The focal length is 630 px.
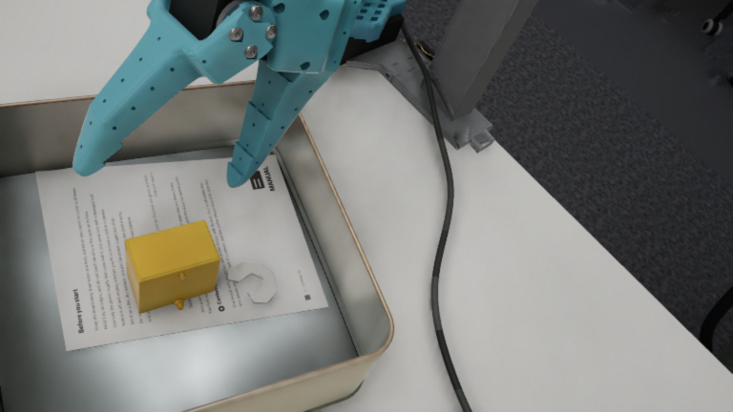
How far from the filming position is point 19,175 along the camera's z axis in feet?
1.151

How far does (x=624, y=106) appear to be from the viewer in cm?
179.3

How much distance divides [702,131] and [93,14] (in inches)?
71.42

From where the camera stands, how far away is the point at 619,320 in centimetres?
41.3

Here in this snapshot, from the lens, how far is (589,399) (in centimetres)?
37.4

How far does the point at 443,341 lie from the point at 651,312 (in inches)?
6.33

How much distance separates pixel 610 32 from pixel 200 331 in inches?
77.24

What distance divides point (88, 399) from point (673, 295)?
141.9 centimetres

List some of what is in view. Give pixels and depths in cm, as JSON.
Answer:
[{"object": "black cable", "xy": [435, 123], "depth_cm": 43.9}, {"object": "white c-shaped clip", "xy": [240, 268], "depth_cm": 35.1}, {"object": "yellow block", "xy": [162, 278], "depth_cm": 30.2}]

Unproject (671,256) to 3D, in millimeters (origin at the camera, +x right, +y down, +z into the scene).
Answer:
(728, 120, 1510)

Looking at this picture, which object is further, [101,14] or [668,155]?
[668,155]

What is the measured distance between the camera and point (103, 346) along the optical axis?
1.024 ft

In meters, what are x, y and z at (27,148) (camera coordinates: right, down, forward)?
(-0.181, -0.031, 0.338)

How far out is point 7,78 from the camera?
38.9 cm

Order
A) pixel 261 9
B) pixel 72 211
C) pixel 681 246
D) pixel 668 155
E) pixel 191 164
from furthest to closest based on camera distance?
pixel 668 155
pixel 681 246
pixel 191 164
pixel 72 211
pixel 261 9

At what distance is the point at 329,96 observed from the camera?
456 mm

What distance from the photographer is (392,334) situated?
11.60 inches

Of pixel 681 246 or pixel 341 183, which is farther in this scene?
pixel 681 246
